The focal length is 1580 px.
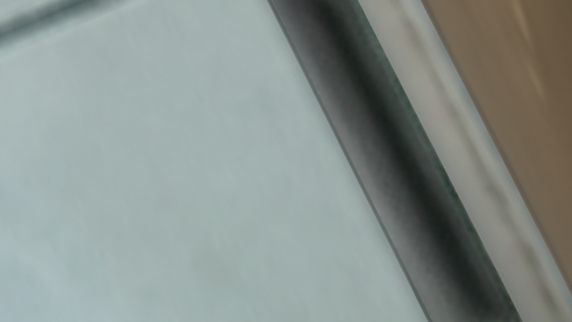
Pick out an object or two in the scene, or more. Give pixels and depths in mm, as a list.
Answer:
- dark strip [412,162]: 381 mm

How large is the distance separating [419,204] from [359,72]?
0.118 ft

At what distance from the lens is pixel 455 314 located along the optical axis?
370 mm

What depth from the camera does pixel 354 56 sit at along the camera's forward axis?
0.388 metres

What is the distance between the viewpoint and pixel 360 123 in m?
0.383

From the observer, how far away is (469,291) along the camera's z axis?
0.372m

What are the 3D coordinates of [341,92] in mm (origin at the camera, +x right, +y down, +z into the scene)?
(13, -17, 385)

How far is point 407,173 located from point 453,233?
0.71 inches

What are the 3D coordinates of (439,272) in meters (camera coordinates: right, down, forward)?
(0.036, 0.026, 0.373)

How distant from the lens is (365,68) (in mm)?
387

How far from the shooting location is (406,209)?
1.238 ft

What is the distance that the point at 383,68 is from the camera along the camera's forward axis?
38.7cm

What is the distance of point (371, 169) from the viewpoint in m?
0.380

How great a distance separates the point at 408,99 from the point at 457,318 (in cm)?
5.5
